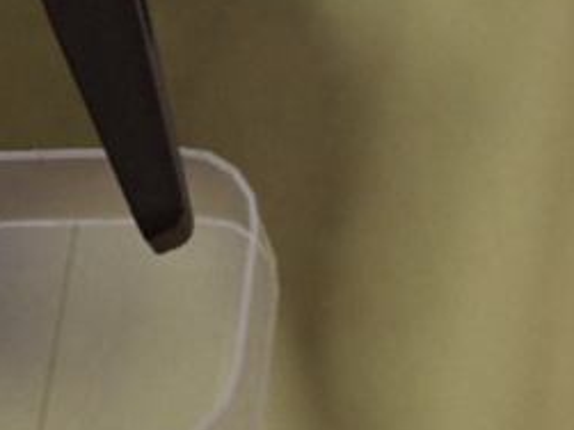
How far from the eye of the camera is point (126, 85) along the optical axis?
156 mm

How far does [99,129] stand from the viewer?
0.156 metres

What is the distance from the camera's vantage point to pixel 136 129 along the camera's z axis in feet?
0.514

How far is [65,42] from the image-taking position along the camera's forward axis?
0.507 ft

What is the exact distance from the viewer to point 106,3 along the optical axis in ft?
0.506

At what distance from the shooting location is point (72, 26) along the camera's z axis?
0.154 metres
